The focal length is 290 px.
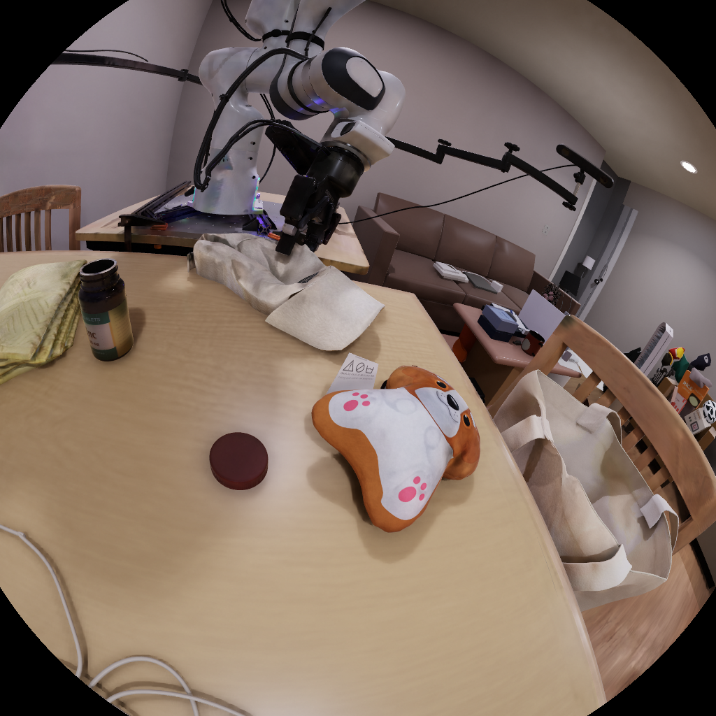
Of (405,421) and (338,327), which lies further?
(338,327)

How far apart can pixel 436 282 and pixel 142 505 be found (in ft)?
6.182

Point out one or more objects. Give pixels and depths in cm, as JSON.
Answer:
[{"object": "wooden chair", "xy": [70, 199], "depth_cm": 37.9}, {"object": "crumpled white cloth", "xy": [315, 315], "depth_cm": 30.3}, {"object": "dark open pill bottle", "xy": [117, 333], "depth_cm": 19.6}, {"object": "dark maroon bottle cap", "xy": [240, 462], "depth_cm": 17.1}]

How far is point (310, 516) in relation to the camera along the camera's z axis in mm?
168

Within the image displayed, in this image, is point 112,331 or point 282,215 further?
point 282,215

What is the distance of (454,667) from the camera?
97mm

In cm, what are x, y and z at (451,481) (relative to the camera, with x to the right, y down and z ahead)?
(7.7, 10.2, 21.9)

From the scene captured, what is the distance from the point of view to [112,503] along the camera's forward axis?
122 millimetres

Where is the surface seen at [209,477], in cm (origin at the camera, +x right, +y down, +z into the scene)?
(-9.8, 7.9, 16.6)

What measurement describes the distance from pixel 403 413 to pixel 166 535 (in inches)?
6.59

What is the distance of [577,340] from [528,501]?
15.09 inches

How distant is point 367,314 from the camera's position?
0.304 meters

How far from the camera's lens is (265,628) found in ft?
0.336

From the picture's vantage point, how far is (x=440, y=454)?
17.5 centimetres

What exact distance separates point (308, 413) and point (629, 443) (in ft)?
1.683

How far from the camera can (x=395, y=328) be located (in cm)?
39.6

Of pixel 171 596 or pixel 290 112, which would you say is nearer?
pixel 171 596

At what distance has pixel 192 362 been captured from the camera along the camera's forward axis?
9.48 inches
